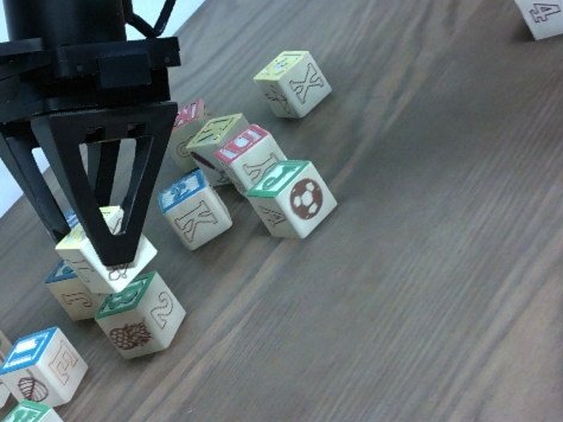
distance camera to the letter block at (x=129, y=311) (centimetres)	77.9
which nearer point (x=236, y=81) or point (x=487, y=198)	point (x=487, y=198)
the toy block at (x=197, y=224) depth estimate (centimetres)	86.3
